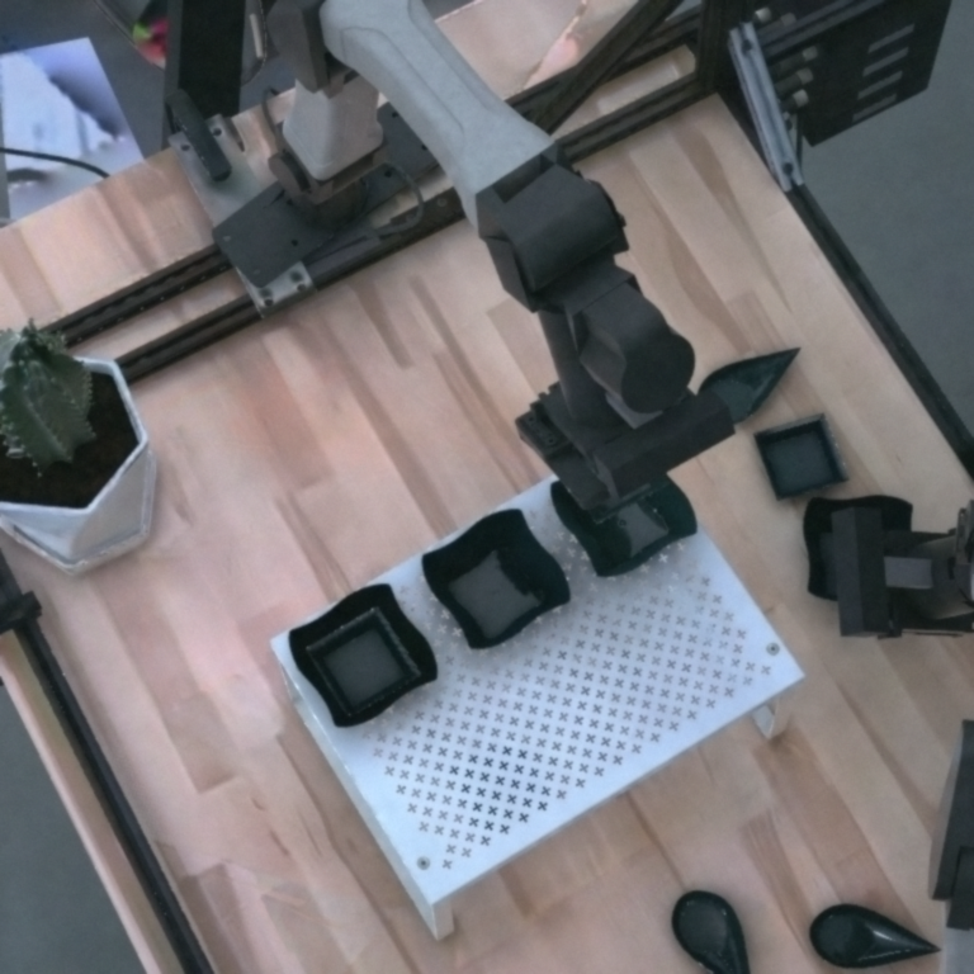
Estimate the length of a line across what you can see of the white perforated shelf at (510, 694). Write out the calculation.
True size ≈ 32.6 cm
Edges: (348, 793), (728, 563)
Size in pixels = √((728 − 348)² + (793 − 563)²) = 444 px
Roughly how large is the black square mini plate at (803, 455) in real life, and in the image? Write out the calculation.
True size ≈ 6.2 cm
Edges: (764, 468), (837, 444)
Size in pixels = √((837 − 764)² + (468 − 444)²) = 77 px
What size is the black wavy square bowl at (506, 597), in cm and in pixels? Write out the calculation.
True size ≈ 8.4 cm
Edges: (446, 610), (543, 548)
Size in pixels = √((543 − 446)² + (610 − 548)²) = 115 px
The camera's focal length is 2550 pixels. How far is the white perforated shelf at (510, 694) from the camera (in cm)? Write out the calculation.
Distance = focal length × true size ÷ size in pixels = 2550 × 32.6 ÷ 444 = 187.2 cm
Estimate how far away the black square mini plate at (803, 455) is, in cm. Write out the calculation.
Distance = focal length × true size ÷ size in pixels = 2550 × 6.2 ÷ 77 = 205.3 cm
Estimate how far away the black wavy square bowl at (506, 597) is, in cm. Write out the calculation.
Distance = focal length × true size ÷ size in pixels = 2550 × 8.4 ÷ 115 = 186.3 cm
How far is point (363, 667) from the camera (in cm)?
184.8
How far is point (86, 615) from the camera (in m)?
2.035
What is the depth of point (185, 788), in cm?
198.3
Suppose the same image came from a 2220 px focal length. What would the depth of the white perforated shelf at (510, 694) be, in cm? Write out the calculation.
Distance = focal length × true size ÷ size in pixels = 2220 × 32.6 ÷ 444 = 163.0 cm
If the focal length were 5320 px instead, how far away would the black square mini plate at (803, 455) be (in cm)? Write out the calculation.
Distance = focal length × true size ÷ size in pixels = 5320 × 6.2 ÷ 77 = 428.4 cm
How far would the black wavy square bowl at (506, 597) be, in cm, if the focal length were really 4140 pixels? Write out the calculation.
Distance = focal length × true size ÷ size in pixels = 4140 × 8.4 ÷ 115 = 302.4 cm
